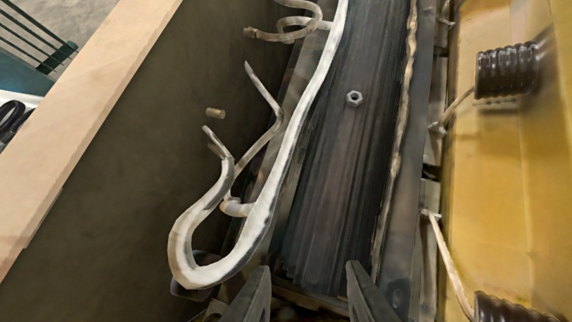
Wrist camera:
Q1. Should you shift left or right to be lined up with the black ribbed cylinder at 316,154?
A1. right

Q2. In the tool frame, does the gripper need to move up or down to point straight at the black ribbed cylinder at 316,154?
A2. down

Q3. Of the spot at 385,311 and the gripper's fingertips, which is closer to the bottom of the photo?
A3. the spot at 385,311

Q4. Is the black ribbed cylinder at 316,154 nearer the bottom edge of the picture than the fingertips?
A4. no

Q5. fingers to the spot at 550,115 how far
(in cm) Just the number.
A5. 29.7

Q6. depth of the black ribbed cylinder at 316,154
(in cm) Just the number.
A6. 25.8

